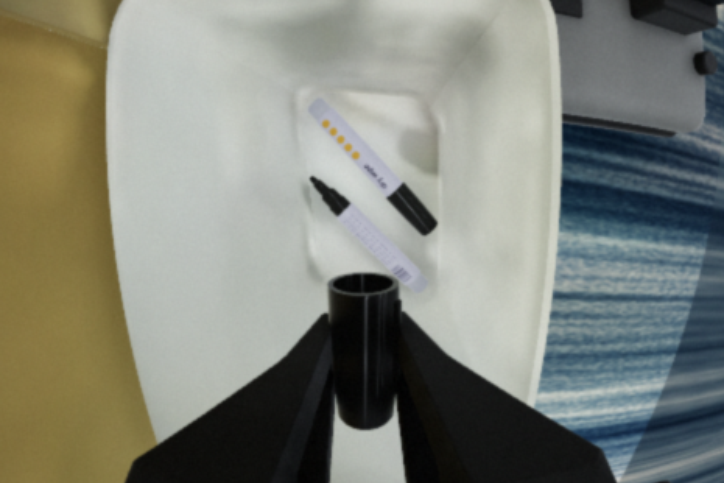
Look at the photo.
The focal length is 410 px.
Is the marker near (385, 245) right of the gripper or left of it? Use a full sentence.
Compared with the jaws, the marker near (385, 245) is off to the right.
what depth is the marker near (385, 245) at
Use a full sentence.
The depth of the marker near (385, 245) is 30.5 centimeters.
